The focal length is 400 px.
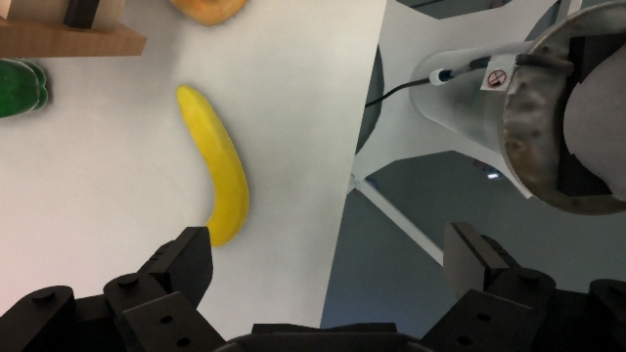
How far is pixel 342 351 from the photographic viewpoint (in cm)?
7.8

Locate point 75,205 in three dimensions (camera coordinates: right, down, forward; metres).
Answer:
(-0.288, 0.036, 0.490)

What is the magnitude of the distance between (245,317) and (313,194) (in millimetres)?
191

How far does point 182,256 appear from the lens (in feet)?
0.397

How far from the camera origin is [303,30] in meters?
0.430

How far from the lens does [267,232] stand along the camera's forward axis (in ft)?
1.614

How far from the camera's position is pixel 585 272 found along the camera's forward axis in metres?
1.309

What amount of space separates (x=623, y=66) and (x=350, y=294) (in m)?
1.105

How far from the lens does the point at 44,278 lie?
0.517 meters

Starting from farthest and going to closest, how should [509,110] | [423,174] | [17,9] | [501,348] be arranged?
[423,174], [509,110], [17,9], [501,348]

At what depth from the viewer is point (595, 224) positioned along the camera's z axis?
1.265 meters

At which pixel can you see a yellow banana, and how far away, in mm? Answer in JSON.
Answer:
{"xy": [197, 120], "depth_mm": 427}

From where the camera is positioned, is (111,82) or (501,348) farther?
(111,82)

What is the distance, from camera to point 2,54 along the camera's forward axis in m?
0.168

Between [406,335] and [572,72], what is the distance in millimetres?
455

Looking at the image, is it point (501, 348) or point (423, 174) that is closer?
point (501, 348)

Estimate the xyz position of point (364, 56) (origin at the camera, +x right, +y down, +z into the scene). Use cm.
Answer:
(5.5, -12.9, 43.5)

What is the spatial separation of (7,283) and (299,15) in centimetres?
49.9
